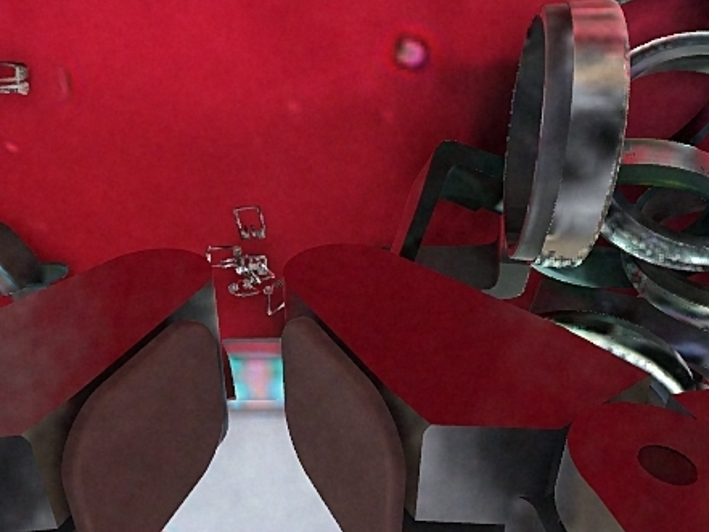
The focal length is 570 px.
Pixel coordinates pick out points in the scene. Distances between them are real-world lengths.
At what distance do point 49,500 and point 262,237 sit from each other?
0.534 ft

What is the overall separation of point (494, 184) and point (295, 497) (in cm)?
11.5

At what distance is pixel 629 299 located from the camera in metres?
0.23

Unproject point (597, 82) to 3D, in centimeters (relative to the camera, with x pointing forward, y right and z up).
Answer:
(12.3, 4.9, 3.8)

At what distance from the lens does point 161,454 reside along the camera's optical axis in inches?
3.17

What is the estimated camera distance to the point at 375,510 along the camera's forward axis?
74mm

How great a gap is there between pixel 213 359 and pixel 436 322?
0.118ft

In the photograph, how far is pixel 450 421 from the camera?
64 mm

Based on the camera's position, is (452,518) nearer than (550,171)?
Yes

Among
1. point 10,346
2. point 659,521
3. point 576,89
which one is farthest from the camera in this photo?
point 576,89

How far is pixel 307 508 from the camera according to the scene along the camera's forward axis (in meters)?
0.14

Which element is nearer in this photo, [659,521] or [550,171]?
[659,521]

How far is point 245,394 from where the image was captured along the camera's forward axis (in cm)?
11.7

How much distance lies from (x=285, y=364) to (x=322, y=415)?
0.01m

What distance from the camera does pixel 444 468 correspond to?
6.6 centimetres

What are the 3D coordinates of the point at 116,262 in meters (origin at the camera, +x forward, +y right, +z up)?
(0.095, -0.041, 0.001)

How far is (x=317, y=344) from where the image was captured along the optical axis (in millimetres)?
78

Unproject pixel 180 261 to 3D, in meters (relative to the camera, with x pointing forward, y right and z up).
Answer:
(0.096, -0.030, 0.001)

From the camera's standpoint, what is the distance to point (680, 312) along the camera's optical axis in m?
0.19

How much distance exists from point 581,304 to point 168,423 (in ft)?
0.64

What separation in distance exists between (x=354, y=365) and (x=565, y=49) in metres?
0.09

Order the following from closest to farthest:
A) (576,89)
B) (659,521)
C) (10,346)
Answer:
(659,521) < (10,346) < (576,89)
